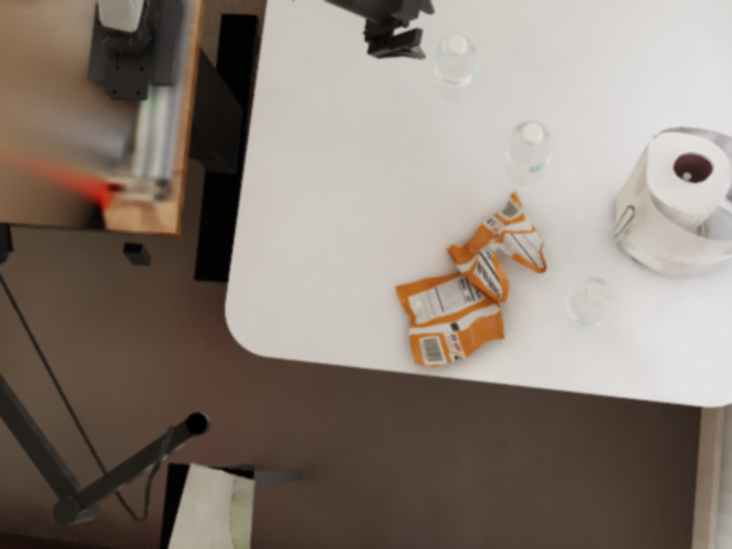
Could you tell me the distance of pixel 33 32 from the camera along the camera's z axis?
1.882 metres

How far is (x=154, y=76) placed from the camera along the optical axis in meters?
1.825

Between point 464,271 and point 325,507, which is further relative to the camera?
point 325,507

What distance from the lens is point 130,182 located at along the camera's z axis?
1827 millimetres

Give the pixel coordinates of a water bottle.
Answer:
[456, 79]

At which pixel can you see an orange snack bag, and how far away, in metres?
[505,226], 1.672 metres

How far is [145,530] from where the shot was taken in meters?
2.496

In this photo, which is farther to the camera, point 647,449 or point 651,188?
point 647,449

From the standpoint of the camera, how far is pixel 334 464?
2480 mm

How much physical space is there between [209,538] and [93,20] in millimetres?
872

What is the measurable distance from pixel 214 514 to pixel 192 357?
0.719 meters

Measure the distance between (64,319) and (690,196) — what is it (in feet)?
5.267

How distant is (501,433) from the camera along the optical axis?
8.064 ft

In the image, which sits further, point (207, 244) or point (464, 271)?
point (207, 244)

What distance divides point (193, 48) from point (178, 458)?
1.026m

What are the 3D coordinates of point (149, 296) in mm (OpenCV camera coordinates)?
(-490, 50, 2574)

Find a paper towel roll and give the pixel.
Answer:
(680, 205)

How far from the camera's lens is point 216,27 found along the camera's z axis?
265.6 centimetres

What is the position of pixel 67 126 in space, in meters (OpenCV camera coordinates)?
(-0.486, -0.241, 1.851)

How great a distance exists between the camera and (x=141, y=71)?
1823mm
